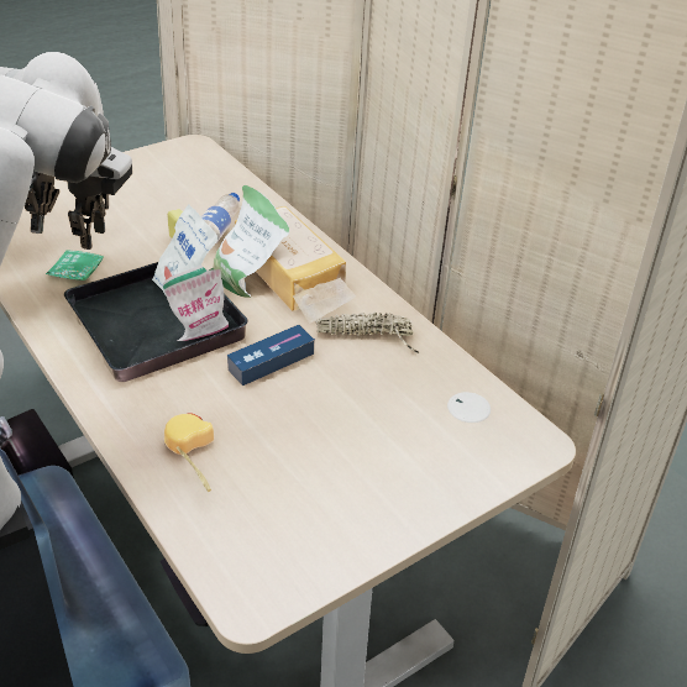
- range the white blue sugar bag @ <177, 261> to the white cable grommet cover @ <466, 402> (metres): 0.6
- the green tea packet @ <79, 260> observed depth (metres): 2.0
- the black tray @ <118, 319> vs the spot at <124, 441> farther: black tray @ <118, 319>
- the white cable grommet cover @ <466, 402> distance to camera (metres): 1.7
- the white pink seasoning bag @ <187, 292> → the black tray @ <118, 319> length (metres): 0.2
